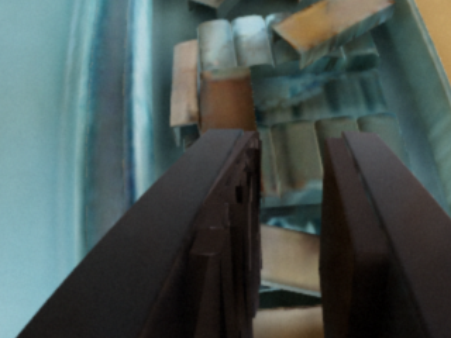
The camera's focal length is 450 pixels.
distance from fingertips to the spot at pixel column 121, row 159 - 4.0 centimetres
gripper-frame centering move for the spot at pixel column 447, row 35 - right: 4.9 centimetres, then up: 3.4 centimetres
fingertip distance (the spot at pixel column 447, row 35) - 8.7 centimetres
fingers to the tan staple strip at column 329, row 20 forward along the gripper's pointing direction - 4.0 centimetres
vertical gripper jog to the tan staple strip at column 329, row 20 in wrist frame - up: 3.5 centimetres
